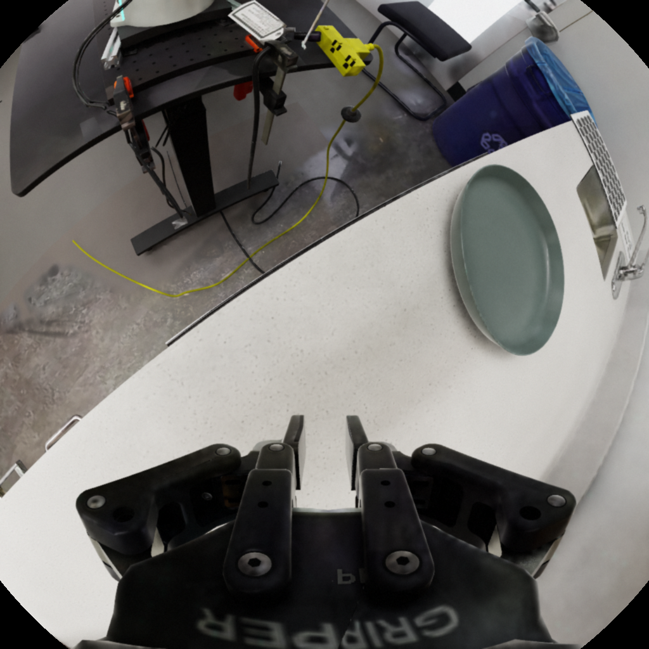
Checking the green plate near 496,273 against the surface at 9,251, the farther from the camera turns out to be the surface at 9,251.
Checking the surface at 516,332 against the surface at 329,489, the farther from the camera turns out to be the surface at 516,332.
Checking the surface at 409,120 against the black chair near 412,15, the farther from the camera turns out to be the surface at 409,120.
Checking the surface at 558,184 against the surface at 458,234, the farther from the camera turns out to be the surface at 558,184.
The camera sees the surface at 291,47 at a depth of 29.5 centimetres.
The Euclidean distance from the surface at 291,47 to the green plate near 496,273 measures 46.0 centimetres.
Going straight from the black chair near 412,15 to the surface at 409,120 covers 64.8 centimetres.
